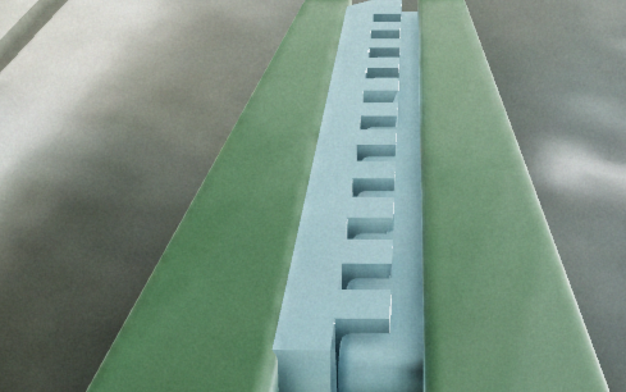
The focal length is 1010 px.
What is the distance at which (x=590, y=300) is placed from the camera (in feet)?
0.274

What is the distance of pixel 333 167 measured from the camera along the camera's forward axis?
0.159 ft

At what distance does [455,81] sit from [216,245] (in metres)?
0.023

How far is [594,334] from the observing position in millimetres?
81

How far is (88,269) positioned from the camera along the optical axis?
0.090 meters

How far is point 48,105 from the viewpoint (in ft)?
0.354

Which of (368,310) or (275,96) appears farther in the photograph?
(275,96)

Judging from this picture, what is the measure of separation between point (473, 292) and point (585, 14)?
0.086 metres

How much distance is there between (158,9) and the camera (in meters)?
0.121

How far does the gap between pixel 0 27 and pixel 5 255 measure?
0.039 m

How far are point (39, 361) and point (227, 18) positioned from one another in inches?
2.01

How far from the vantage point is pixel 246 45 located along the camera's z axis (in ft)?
0.375

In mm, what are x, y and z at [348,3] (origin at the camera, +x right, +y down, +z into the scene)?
(3, -14, 75)

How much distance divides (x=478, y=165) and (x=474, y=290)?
1.1cm

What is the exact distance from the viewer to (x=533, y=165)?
0.316 ft

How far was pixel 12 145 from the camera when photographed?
0.103 meters

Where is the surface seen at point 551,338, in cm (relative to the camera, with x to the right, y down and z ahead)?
(0.8, 0.5, 3.5)

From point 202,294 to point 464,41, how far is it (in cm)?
3.3

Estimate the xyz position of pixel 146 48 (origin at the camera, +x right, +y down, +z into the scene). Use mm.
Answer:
(-19, -17, 115)
